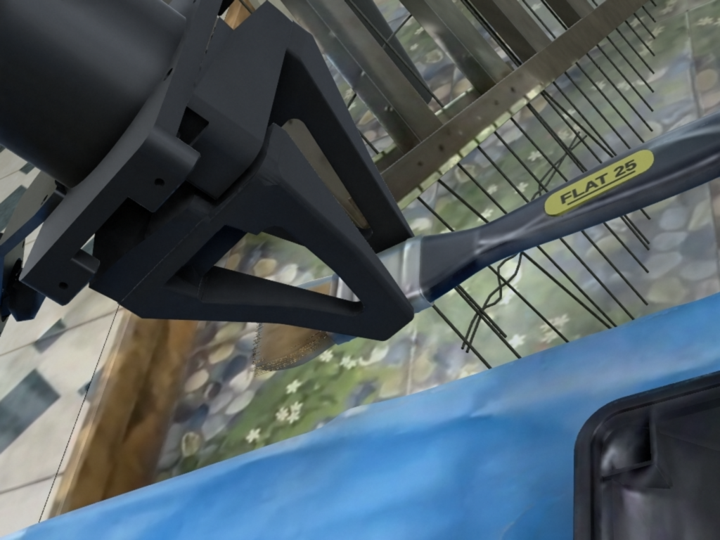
**Question:** Let me know the depth of the paint brush at (x=595, y=188).
(A) 15.8 cm (B) 22.8 cm (C) 11.0 cm (D) 33.0 cm
**Answer:** (D) 33.0 cm

**Question:** Depth estimate for the point at (x=266, y=84), please.
(A) 31.9 cm (B) 22.2 cm
**Answer:** (A) 31.9 cm

**Question:** what is distance of the point at (x=34, y=515) to the camera
(A) 156.4 cm (B) 107.2 cm
**Answer:** (A) 156.4 cm

**Question:** Tell me how far into the scene the point at (x=131, y=88) sits, measured from the camera.
(A) 14.4 cm (B) 20.8 cm (C) 30.3 cm (D) 43.9 cm
**Answer:** (C) 30.3 cm

